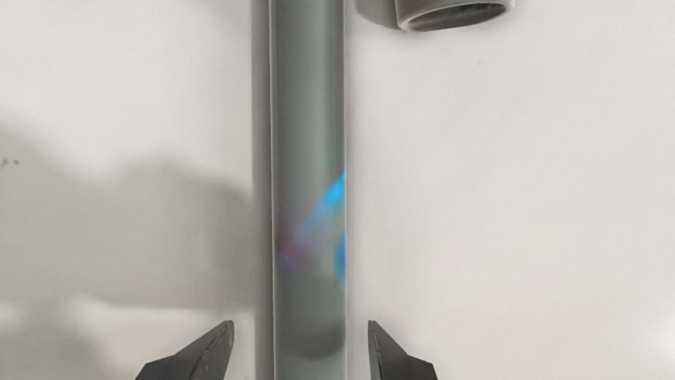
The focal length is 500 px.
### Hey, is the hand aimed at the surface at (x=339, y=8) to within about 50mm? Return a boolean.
False

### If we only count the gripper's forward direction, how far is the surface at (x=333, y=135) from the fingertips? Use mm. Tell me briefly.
Roughly 5mm.

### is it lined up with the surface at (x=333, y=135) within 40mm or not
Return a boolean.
False

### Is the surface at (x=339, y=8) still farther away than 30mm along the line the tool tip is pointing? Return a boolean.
False

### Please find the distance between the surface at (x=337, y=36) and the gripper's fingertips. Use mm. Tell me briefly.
The fingertips are 84mm from the surface at (x=337, y=36).

